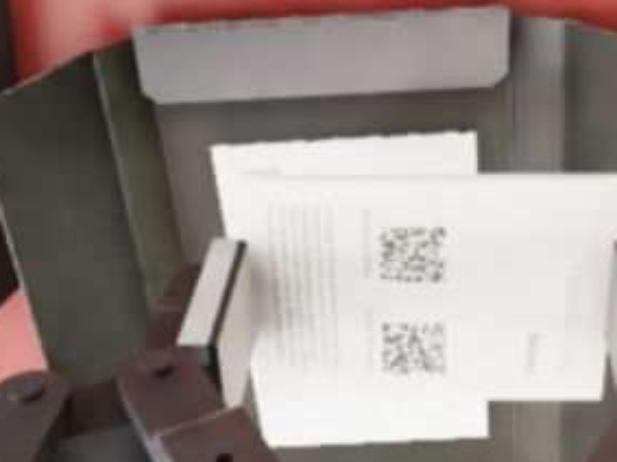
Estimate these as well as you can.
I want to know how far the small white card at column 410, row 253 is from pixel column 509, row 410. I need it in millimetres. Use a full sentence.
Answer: The distance of the small white card at column 410, row 253 from pixel column 509, row 410 is about 139 mm.
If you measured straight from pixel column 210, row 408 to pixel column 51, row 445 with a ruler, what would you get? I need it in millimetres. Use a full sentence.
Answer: A straight line from pixel column 210, row 408 to pixel column 51, row 445 would be 23 mm long.
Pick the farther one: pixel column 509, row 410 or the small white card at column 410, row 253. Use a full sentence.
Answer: Of pixel column 509, row 410 and the small white card at column 410, row 253, the one farther from the camera is pixel column 509, row 410.
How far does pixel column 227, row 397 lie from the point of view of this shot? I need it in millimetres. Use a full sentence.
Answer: In camera coordinates, pixel column 227, row 397 has a depth of 177 mm.
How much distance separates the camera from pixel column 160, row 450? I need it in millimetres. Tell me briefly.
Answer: The depth at pixel column 160, row 450 is 142 mm.
